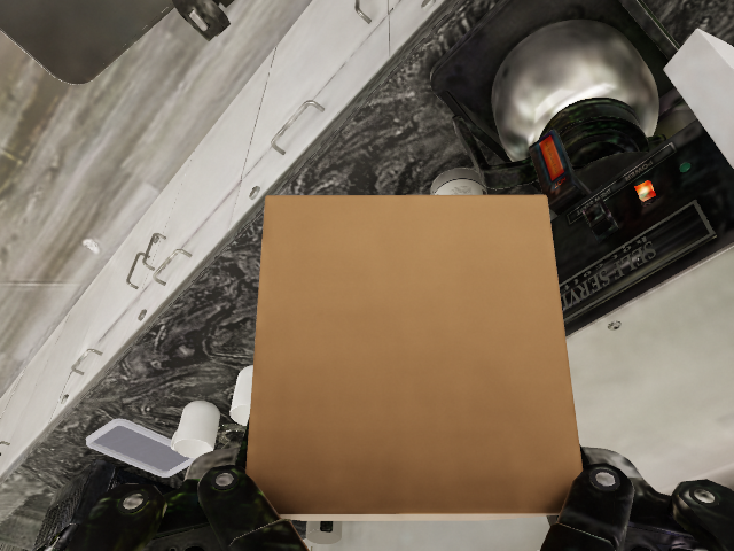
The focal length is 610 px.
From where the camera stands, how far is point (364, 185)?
0.857 m

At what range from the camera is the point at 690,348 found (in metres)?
0.393

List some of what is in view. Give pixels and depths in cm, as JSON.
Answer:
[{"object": "steel coffee pot", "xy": [592, 79], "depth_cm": 61.1}, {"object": "base cabinet door", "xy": [209, 172], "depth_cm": 138.3}, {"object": "white mug", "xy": [201, 419], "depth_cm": 120.8}]

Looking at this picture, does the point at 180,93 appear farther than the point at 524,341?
Yes

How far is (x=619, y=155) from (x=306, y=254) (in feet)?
1.415

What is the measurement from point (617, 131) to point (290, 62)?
0.851 meters

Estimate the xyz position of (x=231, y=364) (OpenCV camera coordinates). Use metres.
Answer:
(-0.257, 0.168, 1.157)

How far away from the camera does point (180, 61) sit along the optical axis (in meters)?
1.654

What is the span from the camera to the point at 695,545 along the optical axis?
0.128 meters

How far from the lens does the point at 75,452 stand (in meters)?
1.406

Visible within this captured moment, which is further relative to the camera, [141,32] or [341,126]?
[341,126]

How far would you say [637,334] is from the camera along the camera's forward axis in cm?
38.6

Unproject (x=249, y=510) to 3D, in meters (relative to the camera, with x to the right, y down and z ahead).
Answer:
(-0.024, 0.049, 0.127)

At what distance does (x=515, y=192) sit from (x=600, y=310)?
50.2 centimetres

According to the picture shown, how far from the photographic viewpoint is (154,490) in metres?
0.132

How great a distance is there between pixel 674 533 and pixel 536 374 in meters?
0.043

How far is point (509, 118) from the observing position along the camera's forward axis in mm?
661

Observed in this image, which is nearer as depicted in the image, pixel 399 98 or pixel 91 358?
pixel 399 98
